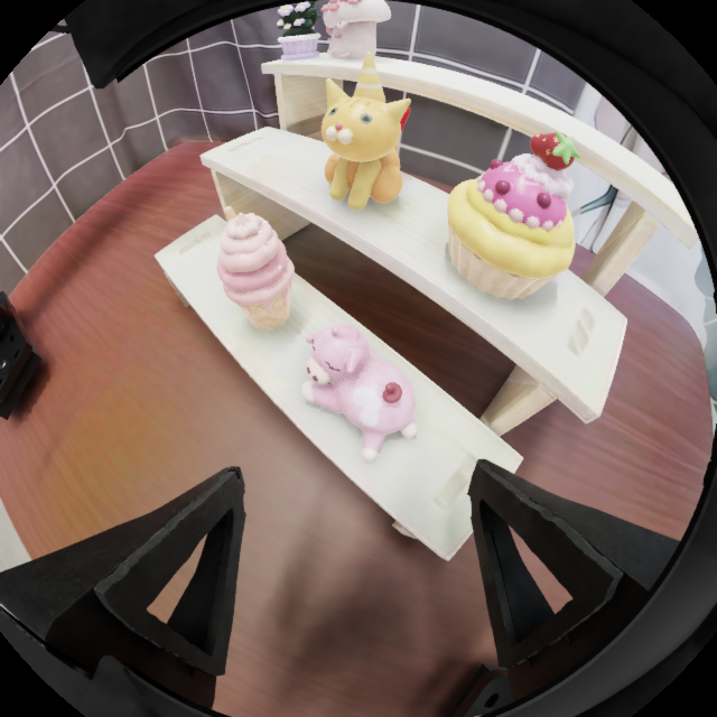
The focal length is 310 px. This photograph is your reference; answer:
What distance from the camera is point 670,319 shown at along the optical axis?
26.1cm

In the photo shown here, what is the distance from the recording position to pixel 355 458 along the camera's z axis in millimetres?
141

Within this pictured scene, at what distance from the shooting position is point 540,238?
0.279ft

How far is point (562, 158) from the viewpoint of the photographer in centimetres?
6.8

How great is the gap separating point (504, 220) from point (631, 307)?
328 mm

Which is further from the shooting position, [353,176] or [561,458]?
[561,458]

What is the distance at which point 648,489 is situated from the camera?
16.8 centimetres

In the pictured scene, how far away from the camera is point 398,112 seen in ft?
0.308

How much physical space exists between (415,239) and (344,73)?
120mm

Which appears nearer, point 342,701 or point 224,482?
point 224,482

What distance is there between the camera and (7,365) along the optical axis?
0.507 ft

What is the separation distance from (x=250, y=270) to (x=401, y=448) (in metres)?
0.108

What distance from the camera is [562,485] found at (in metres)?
0.177

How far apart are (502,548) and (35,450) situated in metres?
0.361

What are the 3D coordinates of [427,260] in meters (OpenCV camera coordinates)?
(0.028, -0.040, 0.122)

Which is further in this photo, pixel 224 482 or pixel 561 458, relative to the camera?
pixel 561 458

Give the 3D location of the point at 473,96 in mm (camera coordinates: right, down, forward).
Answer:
(52, -119, 99)
